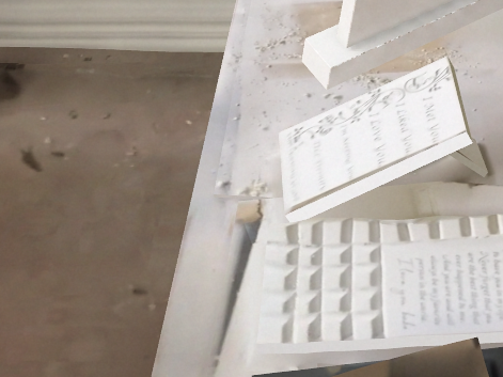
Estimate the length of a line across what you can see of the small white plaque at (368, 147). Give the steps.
Real size: about 19.6 cm
Opposite edges: (282, 175), (466, 116)
Apparent size = sqrt((466 - 282)^2 + (175 - 116)^2) = 193 px
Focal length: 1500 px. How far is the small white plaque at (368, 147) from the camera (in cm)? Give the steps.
Distance from the camera = focal length * real size / apparent size = 1500 * 19.6 / 193 = 152.3 cm
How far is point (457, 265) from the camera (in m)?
1.39
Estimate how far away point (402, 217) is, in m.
1.47
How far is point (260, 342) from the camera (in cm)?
134.7
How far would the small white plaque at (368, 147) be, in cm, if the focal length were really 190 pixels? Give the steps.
Distance from the camera = focal length * real size / apparent size = 190 * 19.6 / 193 = 19.3 cm
